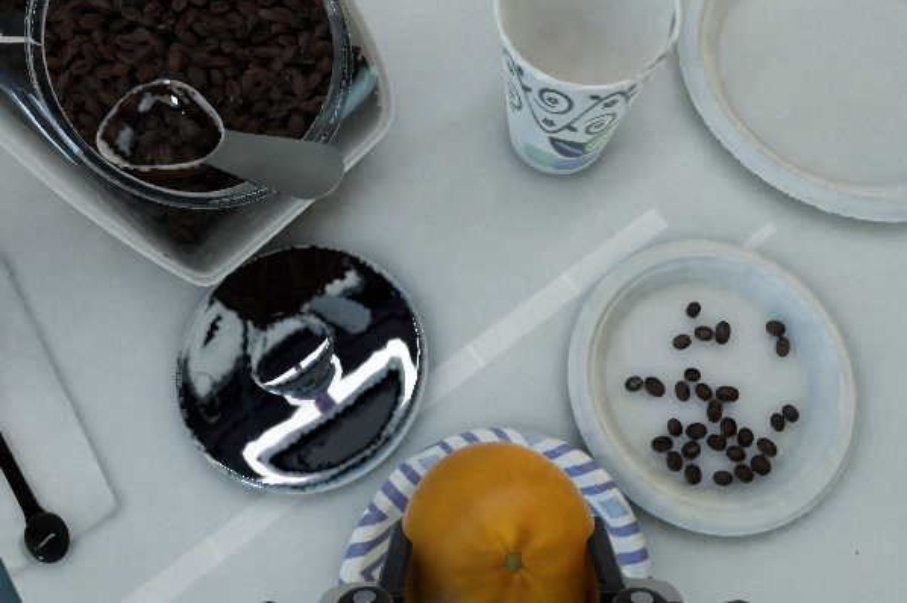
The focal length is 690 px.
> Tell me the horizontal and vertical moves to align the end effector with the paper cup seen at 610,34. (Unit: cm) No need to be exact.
7 right and 19 up
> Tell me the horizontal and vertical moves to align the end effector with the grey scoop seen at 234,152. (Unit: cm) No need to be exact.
11 left and 12 up
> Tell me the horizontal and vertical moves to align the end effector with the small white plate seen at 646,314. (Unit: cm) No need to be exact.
9 right and 3 up
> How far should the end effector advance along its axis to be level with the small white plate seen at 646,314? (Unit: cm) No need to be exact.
20
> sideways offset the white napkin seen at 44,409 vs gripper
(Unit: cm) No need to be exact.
23 left
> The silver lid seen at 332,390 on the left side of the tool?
Yes
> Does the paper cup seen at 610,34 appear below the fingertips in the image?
No
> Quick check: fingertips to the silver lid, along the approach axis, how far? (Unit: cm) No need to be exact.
16
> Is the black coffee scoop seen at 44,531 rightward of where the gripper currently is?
No
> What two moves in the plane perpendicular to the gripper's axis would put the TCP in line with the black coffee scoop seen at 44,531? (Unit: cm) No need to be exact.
22 left and 6 down
